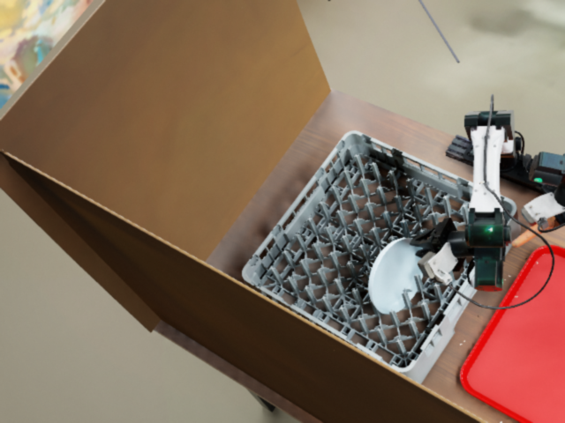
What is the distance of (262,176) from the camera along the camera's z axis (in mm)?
2359

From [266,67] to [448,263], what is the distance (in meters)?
0.71

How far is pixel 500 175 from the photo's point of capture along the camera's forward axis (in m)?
2.18

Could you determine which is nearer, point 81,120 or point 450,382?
point 81,120

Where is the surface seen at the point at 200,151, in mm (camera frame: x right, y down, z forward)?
(-196, -145, 2095)

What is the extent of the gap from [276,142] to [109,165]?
0.60 metres

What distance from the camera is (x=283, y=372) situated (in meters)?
1.72

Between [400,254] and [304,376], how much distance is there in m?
0.51

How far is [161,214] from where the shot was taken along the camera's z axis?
6.785 feet

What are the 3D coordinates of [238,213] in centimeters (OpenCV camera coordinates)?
(-11.7, 0.6, 233.5)

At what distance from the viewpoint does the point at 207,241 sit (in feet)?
7.44

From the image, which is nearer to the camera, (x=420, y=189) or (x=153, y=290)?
(x=153, y=290)

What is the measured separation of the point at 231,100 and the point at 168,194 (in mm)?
278

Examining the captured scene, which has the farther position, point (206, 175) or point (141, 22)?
point (206, 175)

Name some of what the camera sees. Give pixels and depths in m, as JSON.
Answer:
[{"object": "gray dishwasher rack", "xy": [362, 144], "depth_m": 2.273}]

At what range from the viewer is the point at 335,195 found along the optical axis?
2211mm

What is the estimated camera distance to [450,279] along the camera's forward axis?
1780 millimetres

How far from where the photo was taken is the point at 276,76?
7.307ft
